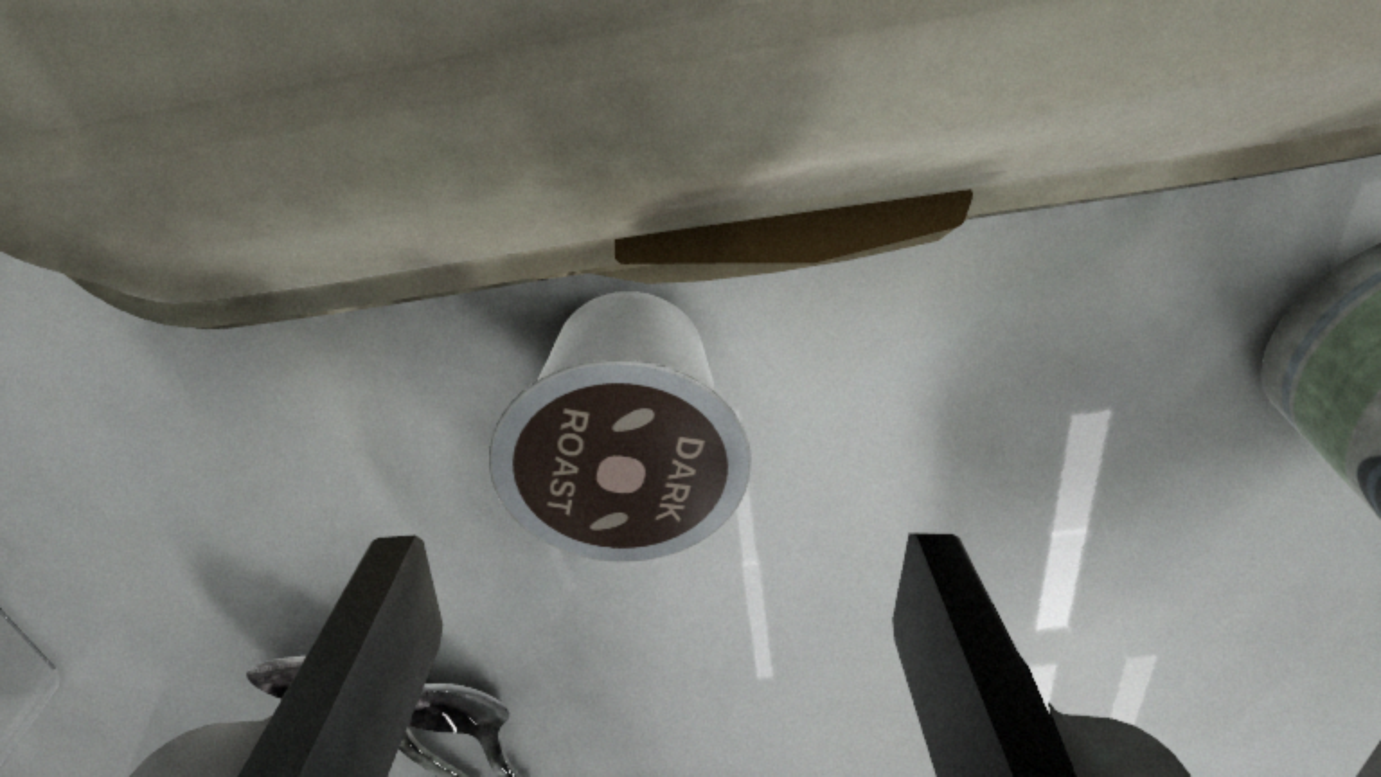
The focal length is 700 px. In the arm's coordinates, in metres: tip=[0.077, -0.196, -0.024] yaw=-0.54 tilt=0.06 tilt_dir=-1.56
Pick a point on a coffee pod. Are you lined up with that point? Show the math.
Coffee pod: at (666, 482)
Spot straight below the gripper: (670, 435)
Gap right in the picture ~ -0.001 m
Gap up in the picture ~ -0.011 m
Picture right, in the arm's axes = (cos(yaw), sin(yaw)) = (cos(-0.54), sin(-0.54)) = (0.858, -0.514)
Picture up, in the arm's axes = (-sin(yaw), cos(yaw)) = (0.514, 0.858)
Move = gap right * picture right + gap up * picture up = -0.001 * (0.858, -0.514) + (-0.011) * (0.514, 0.858) = (-0.007, -0.009) m
New position = tip + move = (0.077, -0.196) + (-0.007, -0.009) = (0.070, -0.205) m
Length of the move = sqrt((-0.007)**2 + (-0.009)**2) = 0.011 m
Lined up (within 0.02 m)? 0.011 < 0.02, so yes
